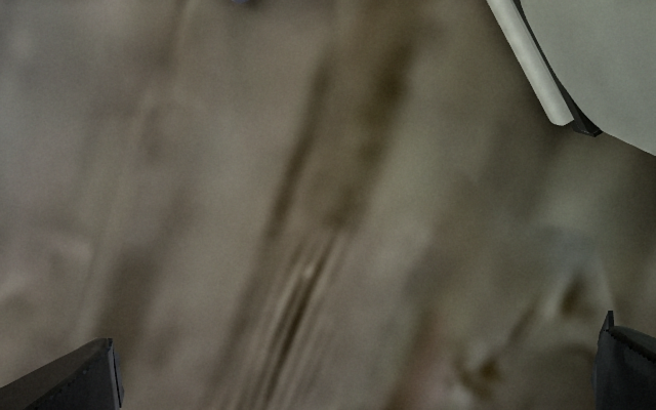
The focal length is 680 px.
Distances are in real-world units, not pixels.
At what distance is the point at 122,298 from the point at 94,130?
113 mm

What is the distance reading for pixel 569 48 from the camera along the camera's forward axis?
1.074 feet

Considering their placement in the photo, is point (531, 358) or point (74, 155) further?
point (531, 358)

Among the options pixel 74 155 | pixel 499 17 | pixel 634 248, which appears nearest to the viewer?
pixel 499 17

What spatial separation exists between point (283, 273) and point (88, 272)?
128 millimetres

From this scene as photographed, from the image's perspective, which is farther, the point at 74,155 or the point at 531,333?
the point at 531,333

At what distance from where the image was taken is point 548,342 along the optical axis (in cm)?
47.2

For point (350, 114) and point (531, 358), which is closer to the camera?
point (350, 114)

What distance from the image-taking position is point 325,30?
0.412 m

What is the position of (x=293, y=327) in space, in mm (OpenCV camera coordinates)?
(-23, 84, 461)

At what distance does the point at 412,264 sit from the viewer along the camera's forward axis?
0.453 m

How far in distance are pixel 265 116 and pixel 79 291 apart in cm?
17.1

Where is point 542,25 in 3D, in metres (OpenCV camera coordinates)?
(0.111, -0.093, 0.350)

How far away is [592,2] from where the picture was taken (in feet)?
0.857

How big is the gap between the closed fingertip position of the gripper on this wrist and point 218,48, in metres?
0.333

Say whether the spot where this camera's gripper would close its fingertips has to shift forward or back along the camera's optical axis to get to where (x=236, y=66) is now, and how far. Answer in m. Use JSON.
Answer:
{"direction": "forward", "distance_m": 0.305}

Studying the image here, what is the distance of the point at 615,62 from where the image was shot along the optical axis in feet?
0.900

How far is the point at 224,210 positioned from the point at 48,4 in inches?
6.37

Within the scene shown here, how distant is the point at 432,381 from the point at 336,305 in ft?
0.294

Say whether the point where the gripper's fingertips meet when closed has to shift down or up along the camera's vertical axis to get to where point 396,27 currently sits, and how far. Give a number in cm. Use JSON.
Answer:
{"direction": "up", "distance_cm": 13.5}

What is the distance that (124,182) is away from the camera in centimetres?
43.0

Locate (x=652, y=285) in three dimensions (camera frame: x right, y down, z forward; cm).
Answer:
(22.3, 5.5, 46.5)

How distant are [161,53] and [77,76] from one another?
5.3cm

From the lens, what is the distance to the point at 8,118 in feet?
1.366

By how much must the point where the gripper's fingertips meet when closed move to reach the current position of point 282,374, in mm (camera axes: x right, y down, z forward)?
(-37, 92, 359)

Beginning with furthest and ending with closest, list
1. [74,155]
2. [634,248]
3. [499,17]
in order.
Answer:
[634,248], [74,155], [499,17]

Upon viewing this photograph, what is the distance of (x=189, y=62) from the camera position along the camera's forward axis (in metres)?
0.413
